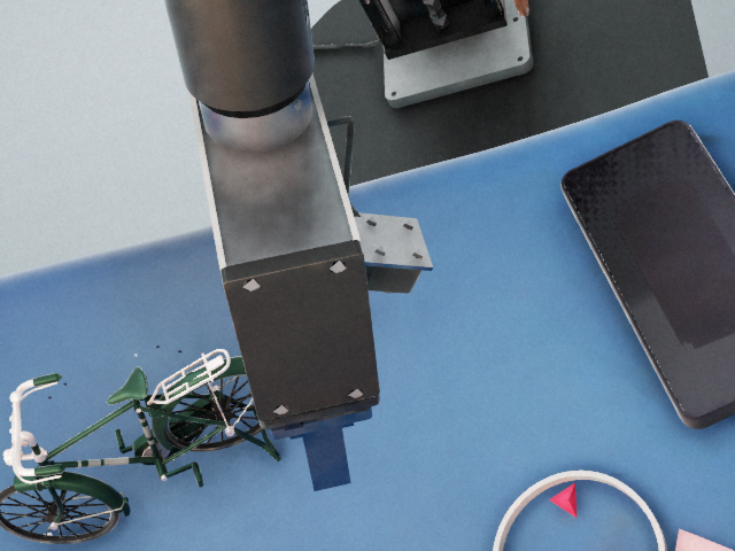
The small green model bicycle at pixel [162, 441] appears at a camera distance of 62.1 cm.
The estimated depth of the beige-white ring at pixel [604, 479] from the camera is 56.5 cm.
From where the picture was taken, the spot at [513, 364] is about 62.3 cm away.
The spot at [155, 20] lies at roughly 214.2 cm from the camera.
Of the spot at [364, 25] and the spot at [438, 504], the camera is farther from the spot at [364, 25].
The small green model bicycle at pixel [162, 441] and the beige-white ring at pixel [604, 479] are 22.8 cm apart.
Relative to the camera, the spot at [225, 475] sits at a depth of 65.8 cm.
